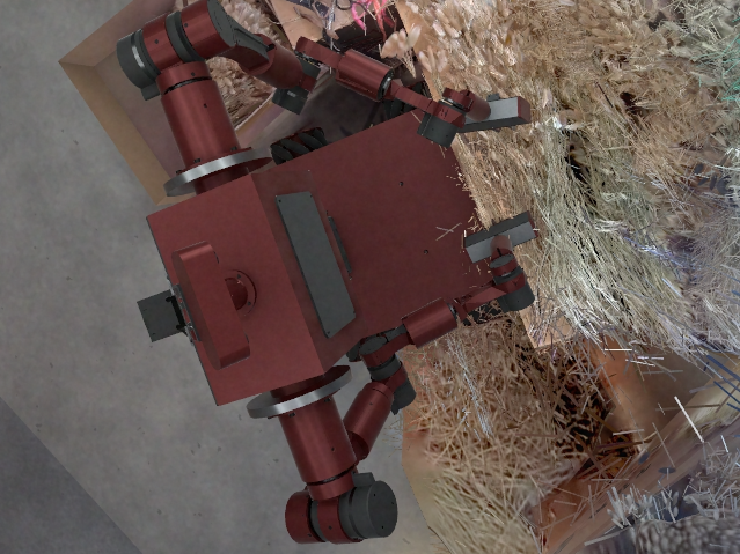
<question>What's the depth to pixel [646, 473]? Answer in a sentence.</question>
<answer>Its depth is about 2.04 m.</answer>
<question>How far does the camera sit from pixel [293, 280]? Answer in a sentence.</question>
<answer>It's 1.07 m away.</answer>
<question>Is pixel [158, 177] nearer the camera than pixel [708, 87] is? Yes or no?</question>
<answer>no</answer>
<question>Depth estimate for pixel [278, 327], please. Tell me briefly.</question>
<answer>Looks like 1.07 m.</answer>
